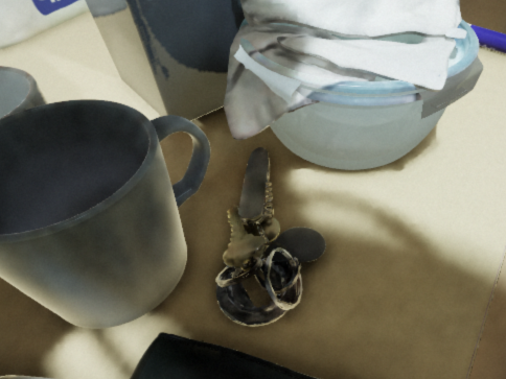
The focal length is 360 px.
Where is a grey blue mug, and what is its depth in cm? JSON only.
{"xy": [100, 189], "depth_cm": 21.7}
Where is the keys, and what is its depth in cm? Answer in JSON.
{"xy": [248, 243], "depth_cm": 21.6}
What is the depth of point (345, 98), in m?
0.200
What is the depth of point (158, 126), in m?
0.179
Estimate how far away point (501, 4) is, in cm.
96.1
